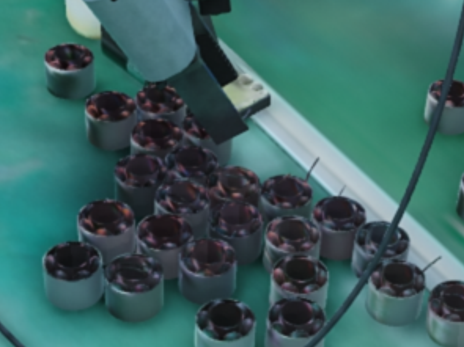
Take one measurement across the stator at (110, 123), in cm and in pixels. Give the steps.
True span ≈ 5.3 cm
Edge pixels: (110, 91), (110, 150)
Span in pixels = 150 - 91 = 59 px
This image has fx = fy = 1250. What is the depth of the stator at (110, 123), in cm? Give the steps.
Distance = focal length · true span / span in pixels = 1250 · 5.3 / 59 = 112.3 cm
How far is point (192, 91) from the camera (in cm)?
96.2
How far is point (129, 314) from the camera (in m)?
0.960
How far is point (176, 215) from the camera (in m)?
1.011
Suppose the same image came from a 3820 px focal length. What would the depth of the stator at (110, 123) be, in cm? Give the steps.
Distance = focal length · true span / span in pixels = 3820 · 5.3 / 59 = 343.2 cm
